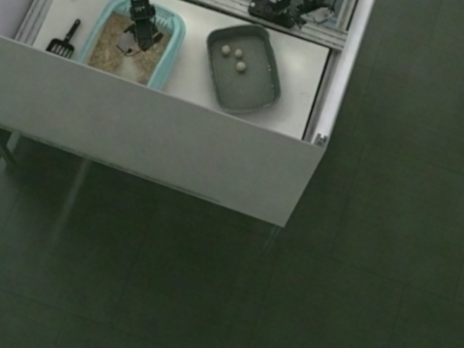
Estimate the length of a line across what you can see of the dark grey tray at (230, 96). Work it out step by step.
Real size ≈ 34.9 cm
Edge pixels: (235, 24), (251, 110)
Size in the image = sqrt((251 - 235)^2 + (110 - 24)^2) = 87 px
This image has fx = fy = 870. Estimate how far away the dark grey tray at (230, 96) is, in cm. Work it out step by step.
Depth = focal length * real size / size in the image = 870 * 34.9 / 87 = 349.0 cm
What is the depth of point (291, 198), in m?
2.922
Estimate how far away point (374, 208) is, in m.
4.100
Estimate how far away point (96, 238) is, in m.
3.908
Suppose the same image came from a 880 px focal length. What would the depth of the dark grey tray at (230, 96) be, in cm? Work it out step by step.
Depth = focal length * real size / size in the image = 880 * 34.9 / 87 = 353.0 cm
